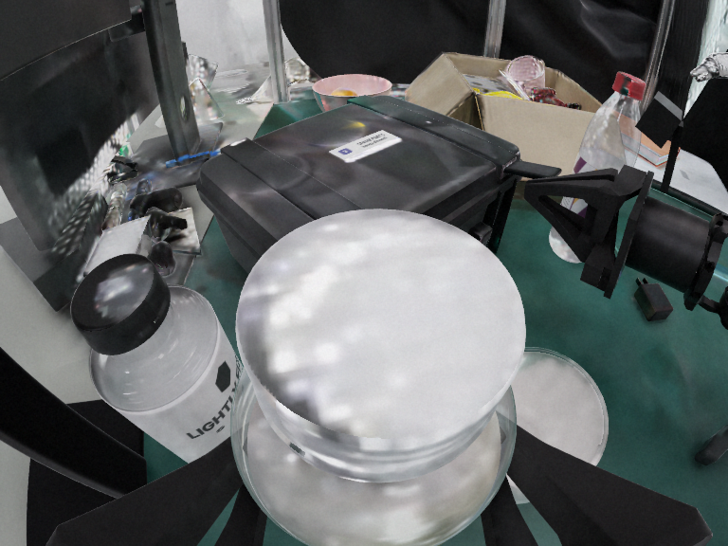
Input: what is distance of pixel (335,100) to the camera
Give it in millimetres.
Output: 579 millimetres
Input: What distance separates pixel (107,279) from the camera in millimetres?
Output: 117 millimetres
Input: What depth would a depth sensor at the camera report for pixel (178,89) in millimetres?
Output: 482 millimetres
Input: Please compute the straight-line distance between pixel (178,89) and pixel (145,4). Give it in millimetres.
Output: 158 millimetres
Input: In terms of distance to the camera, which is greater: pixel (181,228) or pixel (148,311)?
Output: pixel (181,228)
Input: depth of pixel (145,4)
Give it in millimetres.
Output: 347 millimetres
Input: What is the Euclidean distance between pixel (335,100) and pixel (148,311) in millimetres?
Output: 562 millimetres
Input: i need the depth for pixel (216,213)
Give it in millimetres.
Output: 297 millimetres
